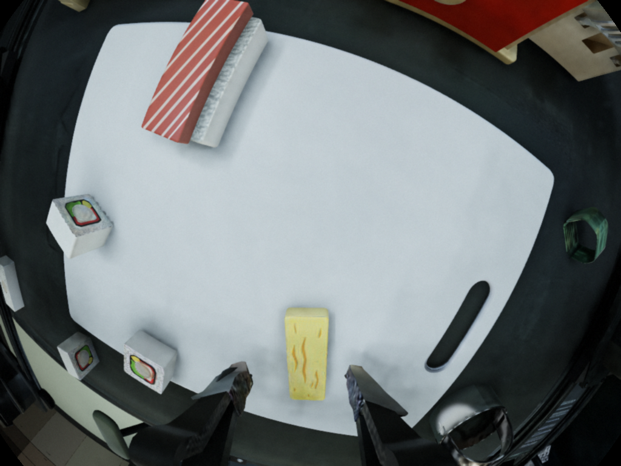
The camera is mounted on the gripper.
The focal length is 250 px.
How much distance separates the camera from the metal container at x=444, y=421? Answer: ~15.9 centimetres
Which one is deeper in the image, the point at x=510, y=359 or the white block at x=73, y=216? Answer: the point at x=510, y=359
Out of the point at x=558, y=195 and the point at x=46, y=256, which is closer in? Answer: the point at x=558, y=195
